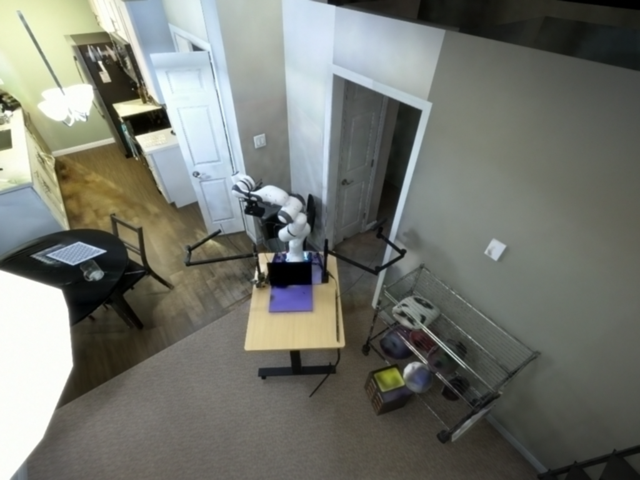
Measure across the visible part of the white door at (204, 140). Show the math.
True size ≈ 45.7 cm
Endpoints: (180, 146), (226, 136)
Apparent size = √((226 - 180)² + (146 - 136)²) = 47 px
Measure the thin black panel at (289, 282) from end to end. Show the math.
True size ≈ 37.5 cm
Endpoints: (289, 261), (290, 311)
Apparent size = √((290 - 289)² + (311 - 261)²) = 50 px
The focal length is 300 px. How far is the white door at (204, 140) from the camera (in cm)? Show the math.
Depth = focal length · true size / apparent size = 300 · 45.7 / 47 = 291.7 cm
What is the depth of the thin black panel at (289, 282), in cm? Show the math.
Depth = focal length · true size / apparent size = 300 · 37.5 / 50 = 225.0 cm
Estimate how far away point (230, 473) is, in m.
2.149
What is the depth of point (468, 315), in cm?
213.3
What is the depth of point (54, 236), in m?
2.757
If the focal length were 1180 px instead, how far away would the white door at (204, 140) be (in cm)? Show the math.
Depth = focal length · true size / apparent size = 1180 · 45.7 / 47 = 1147.4 cm
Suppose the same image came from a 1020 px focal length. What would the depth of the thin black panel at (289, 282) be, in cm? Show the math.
Depth = focal length · true size / apparent size = 1020 · 37.5 / 50 = 765.0 cm
